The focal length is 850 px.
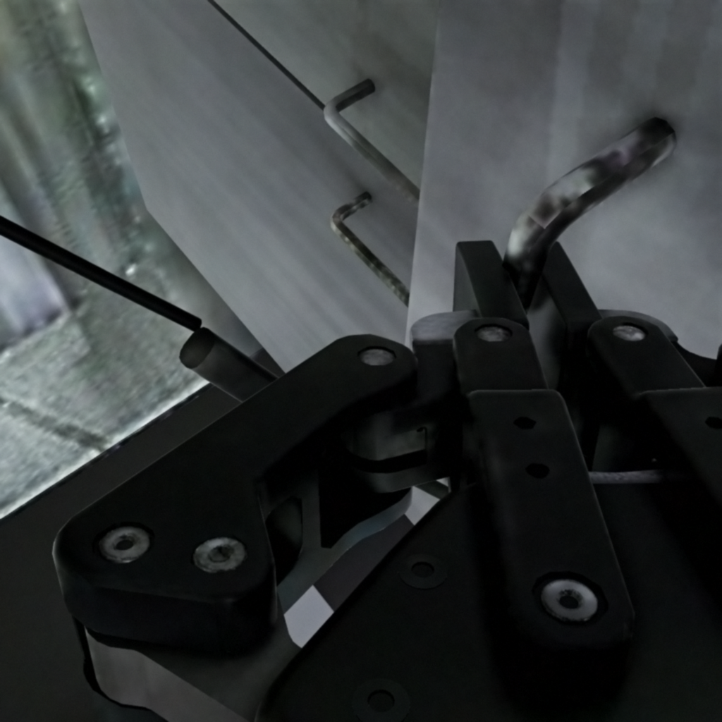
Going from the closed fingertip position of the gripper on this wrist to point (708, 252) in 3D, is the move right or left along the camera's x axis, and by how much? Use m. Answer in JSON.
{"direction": "right", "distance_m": 0.036}

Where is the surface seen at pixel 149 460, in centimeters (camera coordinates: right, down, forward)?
(-42.5, 19.9, 171.1)

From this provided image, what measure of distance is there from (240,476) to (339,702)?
0.031 m

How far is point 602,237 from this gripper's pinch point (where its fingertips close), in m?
0.027

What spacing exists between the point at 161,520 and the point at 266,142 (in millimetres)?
528

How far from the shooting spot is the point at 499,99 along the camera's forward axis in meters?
0.186

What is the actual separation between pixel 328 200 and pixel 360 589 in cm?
48.9

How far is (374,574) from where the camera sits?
9.0 cm

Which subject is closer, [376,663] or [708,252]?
[376,663]

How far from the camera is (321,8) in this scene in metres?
0.433

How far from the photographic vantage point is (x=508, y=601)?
0.255ft

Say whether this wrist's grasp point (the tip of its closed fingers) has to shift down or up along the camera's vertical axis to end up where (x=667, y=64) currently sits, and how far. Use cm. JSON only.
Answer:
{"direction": "up", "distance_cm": 3.5}

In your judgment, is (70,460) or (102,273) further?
(70,460)

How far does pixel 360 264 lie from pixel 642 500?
0.485 m

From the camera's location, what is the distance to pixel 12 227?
0.834 feet

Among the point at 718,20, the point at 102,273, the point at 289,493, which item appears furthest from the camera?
the point at 102,273

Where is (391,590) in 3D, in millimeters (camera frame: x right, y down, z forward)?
(3, 23, 87)

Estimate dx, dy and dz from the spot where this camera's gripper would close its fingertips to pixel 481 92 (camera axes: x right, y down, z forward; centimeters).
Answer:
(-0.2, -4.4, 1.6)

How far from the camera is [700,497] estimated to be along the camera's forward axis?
9.4cm

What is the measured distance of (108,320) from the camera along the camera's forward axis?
1.303 metres

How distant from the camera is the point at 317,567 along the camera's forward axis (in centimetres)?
11.9

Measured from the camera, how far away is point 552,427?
3.94 inches

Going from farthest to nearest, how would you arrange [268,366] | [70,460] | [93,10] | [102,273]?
[268,366] > [70,460] > [93,10] > [102,273]

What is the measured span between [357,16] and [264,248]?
0.338 m

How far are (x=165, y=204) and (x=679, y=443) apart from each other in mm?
891

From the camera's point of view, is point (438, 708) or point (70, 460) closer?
point (438, 708)

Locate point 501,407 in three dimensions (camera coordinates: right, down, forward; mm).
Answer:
(17, 6, 104)
